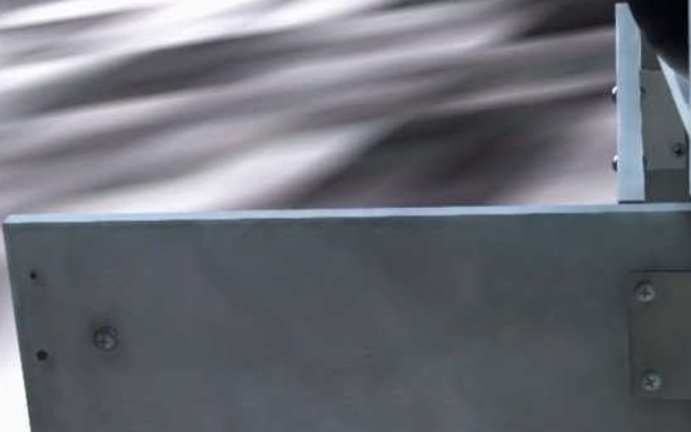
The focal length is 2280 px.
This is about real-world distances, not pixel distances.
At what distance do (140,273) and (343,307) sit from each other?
0.232ft

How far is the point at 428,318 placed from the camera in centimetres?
76.9

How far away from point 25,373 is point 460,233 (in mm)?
165

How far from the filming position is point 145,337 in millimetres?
789

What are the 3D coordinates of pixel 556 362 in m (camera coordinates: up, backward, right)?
(-0.049, -0.767, 0.071)

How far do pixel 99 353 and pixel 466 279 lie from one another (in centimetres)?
13.3

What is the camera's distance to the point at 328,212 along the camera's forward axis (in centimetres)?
76.7

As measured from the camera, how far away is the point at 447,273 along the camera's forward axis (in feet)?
2.500

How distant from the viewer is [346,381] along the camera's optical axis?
0.782m

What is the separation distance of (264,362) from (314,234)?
5.1 centimetres

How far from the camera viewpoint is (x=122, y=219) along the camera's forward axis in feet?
2.547

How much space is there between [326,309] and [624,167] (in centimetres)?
11.5

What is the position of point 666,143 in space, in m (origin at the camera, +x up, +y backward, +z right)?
(0.032, -0.999, 0.141)

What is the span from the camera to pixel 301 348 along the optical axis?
0.780m

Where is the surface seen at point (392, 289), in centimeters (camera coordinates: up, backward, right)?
(-2.5, -76.7, 1.6)

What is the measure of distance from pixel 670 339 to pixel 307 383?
0.412 feet

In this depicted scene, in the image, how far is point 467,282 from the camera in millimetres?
762

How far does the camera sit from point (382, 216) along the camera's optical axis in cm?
75.9
